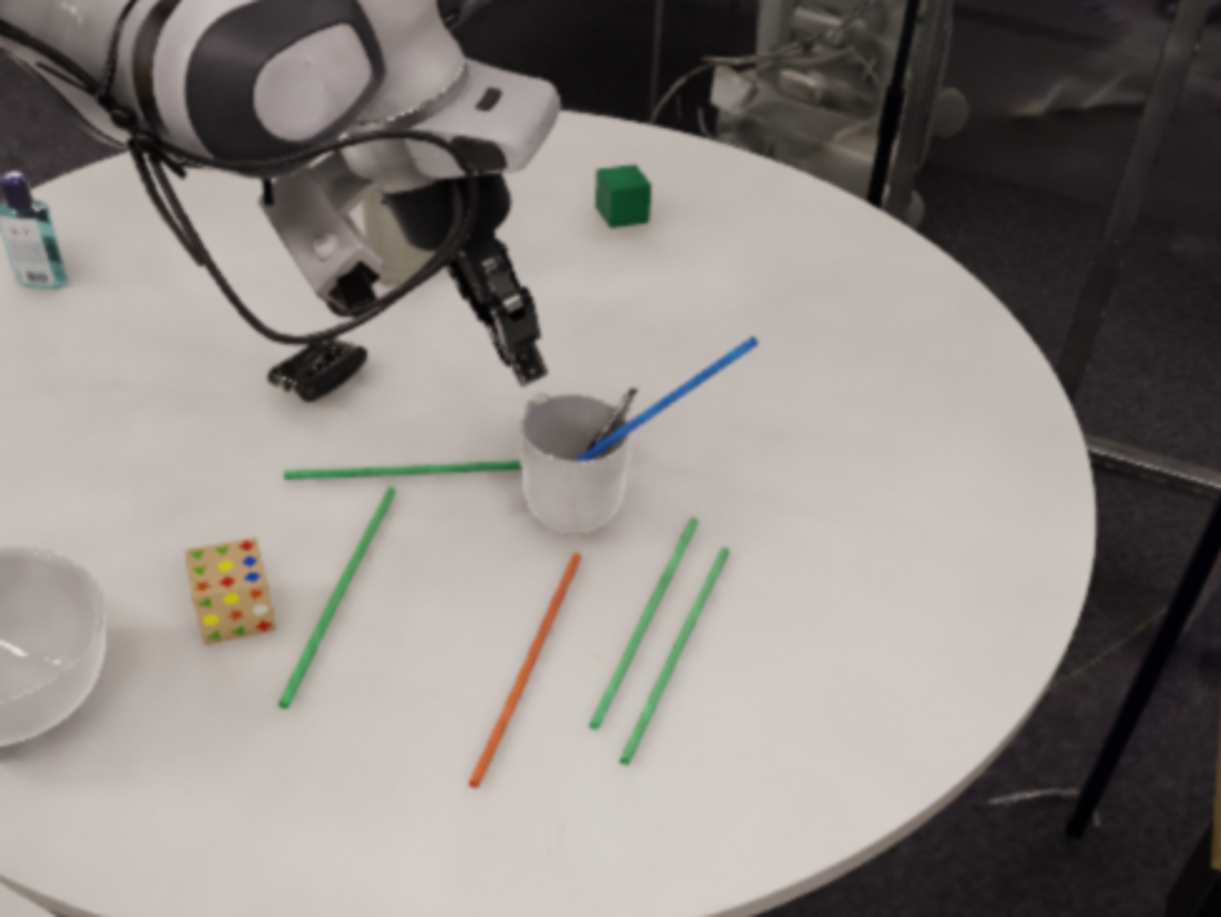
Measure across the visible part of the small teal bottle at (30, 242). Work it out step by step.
True size ~ 8.4 cm
Endpoints: (21, 209), (44, 288)
Size in pixels = sqrt((44 - 21)**2 + (288 - 209)**2) = 82 px
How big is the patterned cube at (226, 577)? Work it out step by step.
True size ~ 7.5 cm
Endpoints: (219, 542), (239, 637)
Size in pixels = sqrt((239 - 219)**2 + (637 - 542)**2) = 97 px
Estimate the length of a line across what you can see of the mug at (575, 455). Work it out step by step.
True size ~ 12.1 cm
Endpoints: (575, 395), (575, 535)
Size in pixels = 535 - 395 = 140 px
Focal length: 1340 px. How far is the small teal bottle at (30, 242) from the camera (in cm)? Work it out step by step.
Depth = focal length * true size / size in pixels = 1340 * 8.4 / 82 = 137.3 cm
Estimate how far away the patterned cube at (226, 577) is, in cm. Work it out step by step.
Depth = focal length * true size / size in pixels = 1340 * 7.5 / 97 = 103.6 cm
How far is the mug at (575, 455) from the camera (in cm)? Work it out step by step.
Depth = focal length * true size / size in pixels = 1340 * 12.1 / 140 = 115.8 cm
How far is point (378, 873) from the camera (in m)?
0.91
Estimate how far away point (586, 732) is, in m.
1.02
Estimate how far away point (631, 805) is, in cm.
97.7
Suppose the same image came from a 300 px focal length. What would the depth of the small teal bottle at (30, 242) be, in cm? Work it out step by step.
Depth = focal length * true size / size in pixels = 300 * 8.4 / 82 = 30.7 cm
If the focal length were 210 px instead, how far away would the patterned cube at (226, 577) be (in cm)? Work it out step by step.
Depth = focal length * true size / size in pixels = 210 * 7.5 / 97 = 16.2 cm
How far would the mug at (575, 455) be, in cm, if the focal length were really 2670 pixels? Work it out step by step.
Depth = focal length * true size / size in pixels = 2670 * 12.1 / 140 = 230.8 cm
